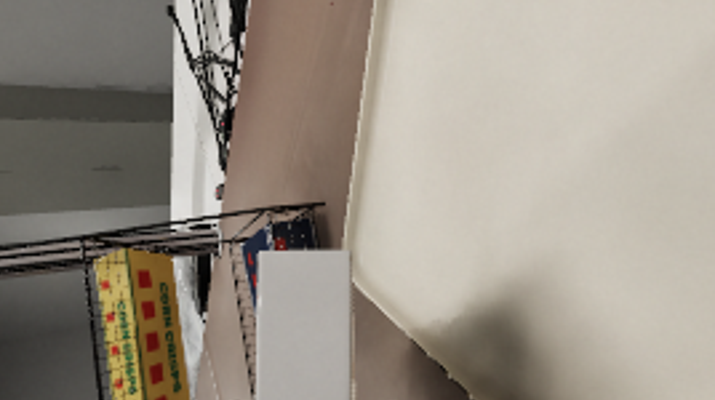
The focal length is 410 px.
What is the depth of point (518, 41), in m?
0.22
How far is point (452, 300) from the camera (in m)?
0.28
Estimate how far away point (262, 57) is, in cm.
58.0
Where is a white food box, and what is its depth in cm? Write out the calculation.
Position in the image: (292, 361)
Endpoints: (256, 389), (354, 390)
Apparent span = sqrt((354 - 256)**2 + (390 - 389)**2) = 98 px
Physical span ~ 3.4 cm
Depth = focal length * physical span / apparent span = 410 * 3.4 / 98 = 14.2 cm
